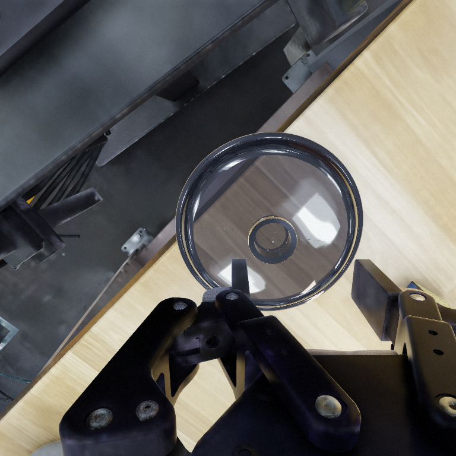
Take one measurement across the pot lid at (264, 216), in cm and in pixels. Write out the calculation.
Physical size ≈ 12.2 cm
Endpoints: (184, 186), (356, 252)
Size in pixels = sqrt((356 - 184)^2 + (252 - 186)^2) = 184 px
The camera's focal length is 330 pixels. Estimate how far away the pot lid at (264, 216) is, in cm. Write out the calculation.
Depth = focal length * physical size / size in pixels = 330 * 12.2 / 184 = 21.9 cm
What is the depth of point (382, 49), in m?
0.192
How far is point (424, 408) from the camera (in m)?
0.069
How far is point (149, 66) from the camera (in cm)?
15.6
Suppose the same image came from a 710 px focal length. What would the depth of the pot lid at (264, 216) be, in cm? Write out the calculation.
Depth = focal length * physical size / size in pixels = 710 * 12.2 / 184 = 47.1 cm
